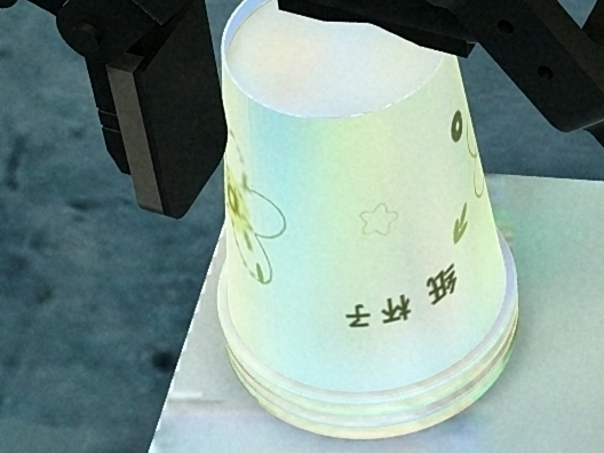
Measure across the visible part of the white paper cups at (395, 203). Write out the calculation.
Real size ≈ 6.6 cm
Endpoints: (225, 201), (490, 205)
Size in the image = √((490 − 225)² + (205 − 201)²) = 265 px
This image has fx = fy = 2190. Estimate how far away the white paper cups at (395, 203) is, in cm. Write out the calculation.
Distance = focal length × real size ÷ size in the image = 2190 × 6.6 ÷ 265 = 54.5 cm
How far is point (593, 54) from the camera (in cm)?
30.7
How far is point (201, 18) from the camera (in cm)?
37.2
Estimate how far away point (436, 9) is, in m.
0.317
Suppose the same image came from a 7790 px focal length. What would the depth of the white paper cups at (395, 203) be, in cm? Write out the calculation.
Distance = focal length × real size ÷ size in the image = 7790 × 6.6 ÷ 265 = 194.0 cm
